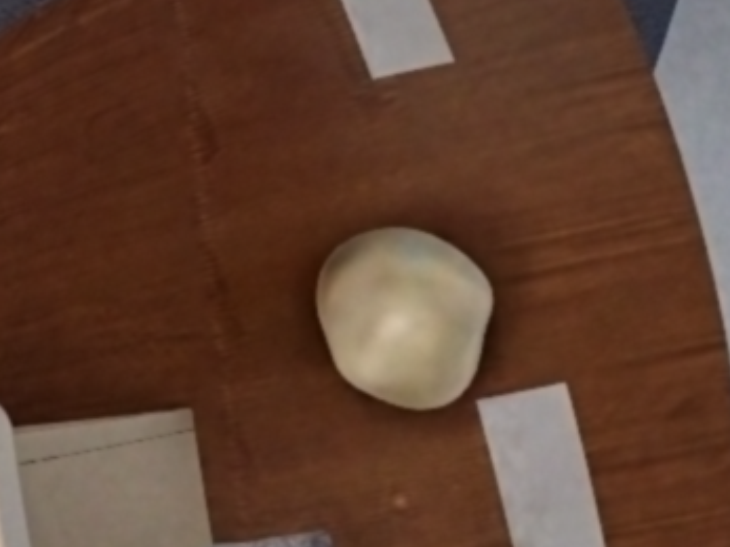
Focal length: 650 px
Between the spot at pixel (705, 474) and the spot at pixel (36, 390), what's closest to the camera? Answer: the spot at pixel (705, 474)
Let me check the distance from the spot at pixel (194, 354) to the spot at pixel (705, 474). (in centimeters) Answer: 16.7 cm
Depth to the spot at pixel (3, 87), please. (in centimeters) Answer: 25.4 cm
